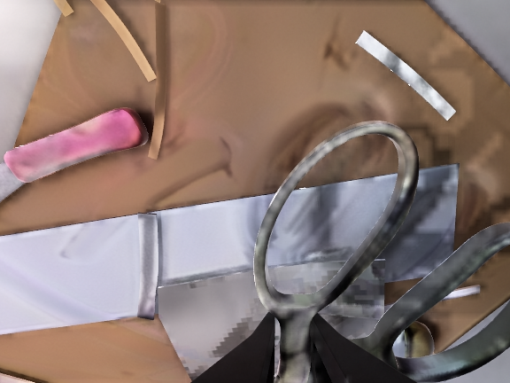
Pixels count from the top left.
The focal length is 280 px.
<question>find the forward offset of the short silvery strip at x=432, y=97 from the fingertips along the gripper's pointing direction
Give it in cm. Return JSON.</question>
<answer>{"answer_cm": 1.6}</answer>
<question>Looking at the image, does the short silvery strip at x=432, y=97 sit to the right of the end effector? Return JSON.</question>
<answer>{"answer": true}</answer>
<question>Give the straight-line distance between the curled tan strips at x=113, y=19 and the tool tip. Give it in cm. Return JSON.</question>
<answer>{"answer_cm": 15.8}</answer>
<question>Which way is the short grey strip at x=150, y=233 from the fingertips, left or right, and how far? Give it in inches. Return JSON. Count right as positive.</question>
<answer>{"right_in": -3.0}</answer>
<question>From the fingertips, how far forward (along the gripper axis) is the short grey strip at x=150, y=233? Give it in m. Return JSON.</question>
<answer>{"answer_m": 0.024}</answer>
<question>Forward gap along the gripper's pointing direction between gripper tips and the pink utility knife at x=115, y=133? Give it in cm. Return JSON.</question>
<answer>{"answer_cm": 1.1}</answer>
